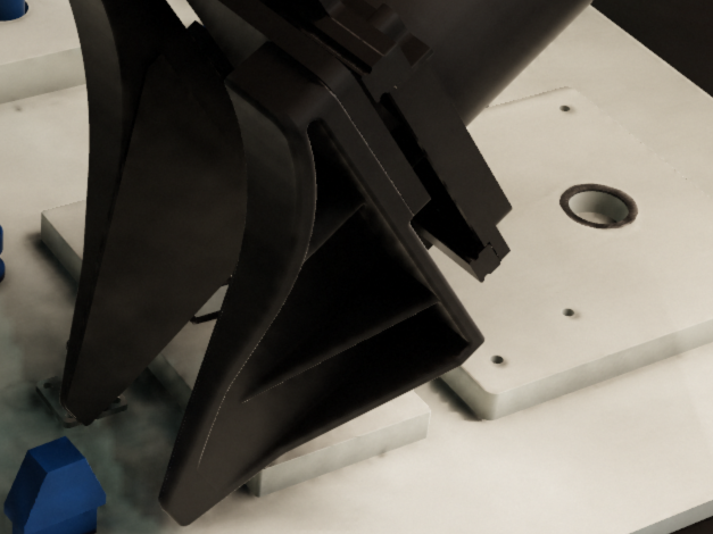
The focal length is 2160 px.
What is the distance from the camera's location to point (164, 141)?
0.487m

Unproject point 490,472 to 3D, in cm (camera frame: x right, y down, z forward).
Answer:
(3.3, 5.0, 52.8)

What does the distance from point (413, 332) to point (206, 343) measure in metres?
0.071

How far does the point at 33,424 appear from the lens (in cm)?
52.6

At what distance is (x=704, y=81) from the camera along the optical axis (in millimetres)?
703

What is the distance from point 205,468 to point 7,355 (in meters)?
0.087

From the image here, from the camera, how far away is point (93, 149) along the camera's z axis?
48.9cm

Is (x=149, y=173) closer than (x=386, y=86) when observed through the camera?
No

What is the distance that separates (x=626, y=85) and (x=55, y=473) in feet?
0.905

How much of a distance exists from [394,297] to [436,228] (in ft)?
0.085

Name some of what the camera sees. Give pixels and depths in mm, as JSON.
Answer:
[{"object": "blue upright block", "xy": [56, 490], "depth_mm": 479}]

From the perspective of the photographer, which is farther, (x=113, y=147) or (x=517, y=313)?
(x=517, y=313)

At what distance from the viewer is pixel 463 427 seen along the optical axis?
54.0cm

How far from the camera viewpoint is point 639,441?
0.542 meters

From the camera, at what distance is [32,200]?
0.601m

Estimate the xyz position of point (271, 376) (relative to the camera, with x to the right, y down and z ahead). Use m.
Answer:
(-0.019, 0.024, 0.474)

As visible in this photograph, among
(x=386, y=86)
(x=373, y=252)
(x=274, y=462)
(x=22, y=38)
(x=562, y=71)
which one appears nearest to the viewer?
(x=386, y=86)

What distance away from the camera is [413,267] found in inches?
18.24
